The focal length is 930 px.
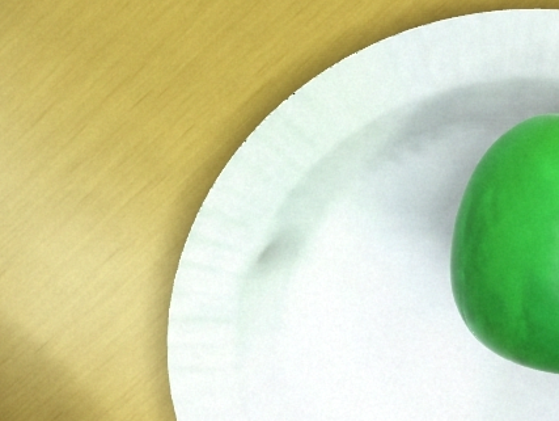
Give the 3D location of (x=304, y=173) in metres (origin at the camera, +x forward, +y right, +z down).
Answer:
(0.298, 0.008, -0.012)

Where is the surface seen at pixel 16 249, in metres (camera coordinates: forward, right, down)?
(0.324, -0.091, 0.014)

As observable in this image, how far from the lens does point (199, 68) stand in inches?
11.97

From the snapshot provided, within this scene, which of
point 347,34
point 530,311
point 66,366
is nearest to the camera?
point 530,311

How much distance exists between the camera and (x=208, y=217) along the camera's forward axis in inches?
11.77

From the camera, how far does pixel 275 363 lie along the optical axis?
32.4 centimetres

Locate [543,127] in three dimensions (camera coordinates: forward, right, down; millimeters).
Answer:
(252, 73, -23)

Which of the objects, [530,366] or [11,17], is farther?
[11,17]

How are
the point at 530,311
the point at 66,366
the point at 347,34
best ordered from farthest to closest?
the point at 66,366 > the point at 347,34 > the point at 530,311

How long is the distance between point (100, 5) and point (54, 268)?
91mm

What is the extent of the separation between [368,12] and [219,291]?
103 millimetres

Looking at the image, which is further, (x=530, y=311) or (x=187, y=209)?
(x=187, y=209)

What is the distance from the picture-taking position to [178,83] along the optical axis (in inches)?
12.03

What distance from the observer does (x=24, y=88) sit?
30.9 cm

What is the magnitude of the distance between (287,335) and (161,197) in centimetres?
6.4

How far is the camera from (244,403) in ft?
1.04

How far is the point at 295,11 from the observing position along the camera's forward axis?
0.976 feet

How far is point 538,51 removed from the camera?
282mm

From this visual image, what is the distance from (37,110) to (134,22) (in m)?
0.04

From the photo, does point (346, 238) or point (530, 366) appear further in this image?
point (346, 238)

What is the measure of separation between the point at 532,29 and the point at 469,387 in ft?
0.41

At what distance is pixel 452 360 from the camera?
321 millimetres

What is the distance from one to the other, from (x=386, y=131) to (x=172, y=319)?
0.307 feet
